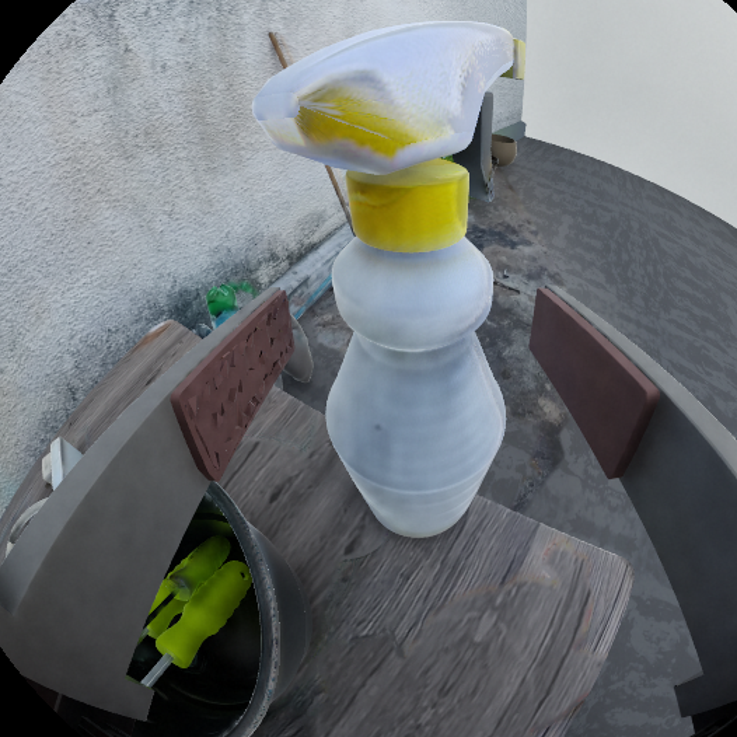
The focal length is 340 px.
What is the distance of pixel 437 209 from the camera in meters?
0.063

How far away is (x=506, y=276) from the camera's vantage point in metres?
1.453

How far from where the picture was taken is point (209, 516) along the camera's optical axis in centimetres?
20.4

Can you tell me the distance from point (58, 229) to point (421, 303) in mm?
965

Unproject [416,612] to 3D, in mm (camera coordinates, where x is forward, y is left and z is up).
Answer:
(195, -30, -175)

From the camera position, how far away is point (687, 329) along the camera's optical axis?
1167 mm

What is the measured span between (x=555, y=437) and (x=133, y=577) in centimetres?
114.8

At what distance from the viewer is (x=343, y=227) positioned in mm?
1474

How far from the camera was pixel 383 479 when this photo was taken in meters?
0.122

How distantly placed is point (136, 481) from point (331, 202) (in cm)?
150.6

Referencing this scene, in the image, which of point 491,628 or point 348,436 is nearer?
point 348,436

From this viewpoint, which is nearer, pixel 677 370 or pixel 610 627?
pixel 610 627

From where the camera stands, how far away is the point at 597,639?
0.152 m

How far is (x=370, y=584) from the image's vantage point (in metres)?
0.213

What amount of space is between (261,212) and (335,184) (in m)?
0.282

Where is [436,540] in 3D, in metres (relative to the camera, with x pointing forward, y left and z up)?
(0.228, -0.049, -0.130)

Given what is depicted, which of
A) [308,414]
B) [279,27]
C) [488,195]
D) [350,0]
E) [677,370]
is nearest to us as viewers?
[488,195]
